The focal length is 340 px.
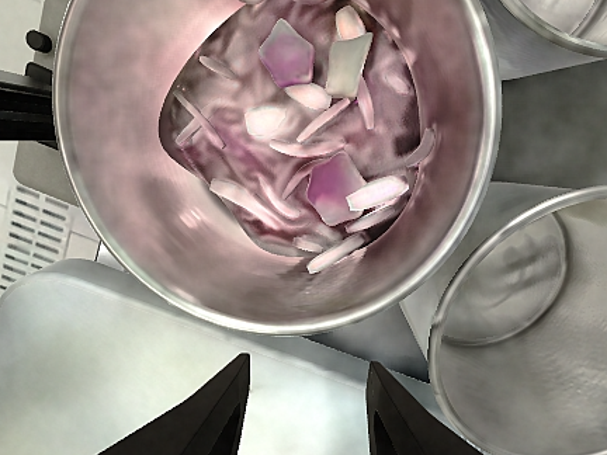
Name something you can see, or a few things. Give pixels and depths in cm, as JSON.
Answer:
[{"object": "empty steel pot", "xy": [534, 350], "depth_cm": 20.3}]

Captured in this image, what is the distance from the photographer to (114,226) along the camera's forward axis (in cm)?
11.8

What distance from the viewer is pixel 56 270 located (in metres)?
0.195

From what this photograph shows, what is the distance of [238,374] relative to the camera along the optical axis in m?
0.091

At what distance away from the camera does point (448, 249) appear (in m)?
0.114

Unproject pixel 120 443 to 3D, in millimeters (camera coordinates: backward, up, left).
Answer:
(-58, -38, 32)

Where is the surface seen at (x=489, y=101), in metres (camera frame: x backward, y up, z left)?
(-0.104, 0.038, -0.057)

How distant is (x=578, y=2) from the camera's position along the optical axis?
175 mm

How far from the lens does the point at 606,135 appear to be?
0.630ft

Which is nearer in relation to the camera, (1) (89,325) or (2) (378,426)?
(2) (378,426)

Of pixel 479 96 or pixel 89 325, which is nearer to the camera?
pixel 479 96

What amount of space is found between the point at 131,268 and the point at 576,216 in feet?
0.734

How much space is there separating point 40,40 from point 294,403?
95.4 cm

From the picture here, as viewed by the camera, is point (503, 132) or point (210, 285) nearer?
point (210, 285)

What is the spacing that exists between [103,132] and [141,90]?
0.096 ft

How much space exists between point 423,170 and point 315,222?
0.054m

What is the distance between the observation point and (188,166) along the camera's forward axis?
155 millimetres

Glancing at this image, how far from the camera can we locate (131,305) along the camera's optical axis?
0.631ft
